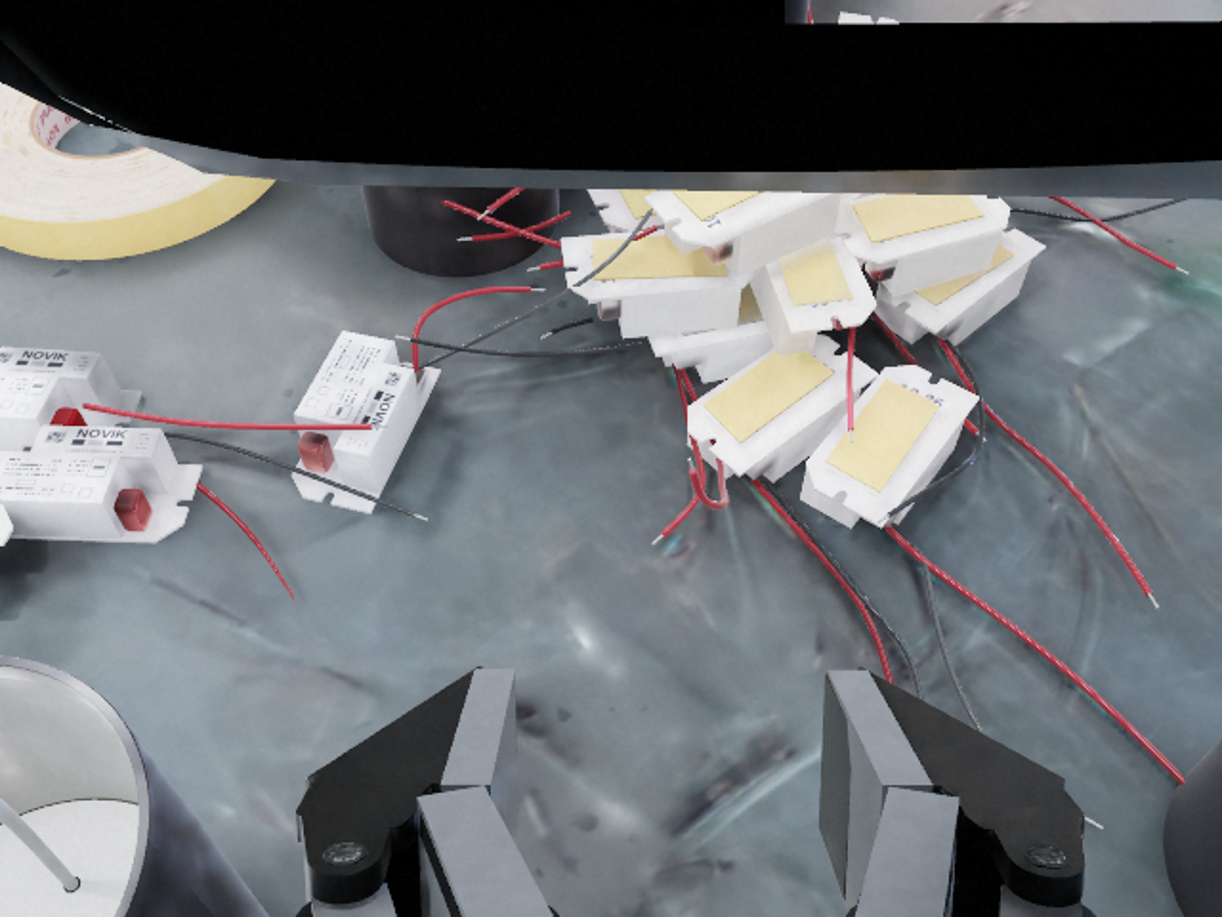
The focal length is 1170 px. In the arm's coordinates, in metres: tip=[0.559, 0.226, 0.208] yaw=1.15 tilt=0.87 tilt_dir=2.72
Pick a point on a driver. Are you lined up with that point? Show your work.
Driver: at (113, 493)
Going straight down, the gripper lands: below the picture
Gap right in the picture ~ -0.220 m
Gap up in the picture ~ 0.220 m
Picture right, in the arm's axes = (cos(yaw), sin(yaw)) = (cos(1.15), sin(1.15)) = (0.408, 0.913)
Picture up, in the arm's axes = (-sin(yaw), cos(yaw)) = (-0.913, 0.408)
Move = gap right * picture right + gap up * picture up = -0.220 * (0.408, 0.913) + 0.220 * (-0.913, 0.408) = (-0.291, -0.111) m
Goal = tip + move = (0.559, 0.226) + (-0.291, -0.111) = (0.268, 0.115) m
Length of the move = sqrt((-0.291)**2 + (-0.111)**2) = 0.311 m
Lined up (within 0.02 m)? 0.311 >= 0.02, so no
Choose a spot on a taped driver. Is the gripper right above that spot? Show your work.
Taped driver: at (795, 388)
Going straight down, the gripper lands: below the picture
Gap right in the picture ~ 0.073 m
Gap up in the picture ~ 0.272 m
Picture right, in the arm's axes = (cos(yaw), sin(yaw)) = (cos(1.15), sin(1.15)) = (0.408, 0.913)
Picture up, in the arm's axes = (-sin(yaw), cos(yaw)) = (-0.913, 0.408)
Move = gap right * picture right + gap up * picture up = 0.073 * (0.408, 0.913) + 0.272 * (-0.913, 0.408) = (-0.219, 0.178) m
Goal = tip + move = (0.559, 0.226) + (-0.219, 0.178) = (0.340, 0.404) m
Length of the move = sqrt((-0.219)**2 + 0.178**2) = 0.282 m
Lined up (within 0.02 m)? 0.282 >= 0.02, so no
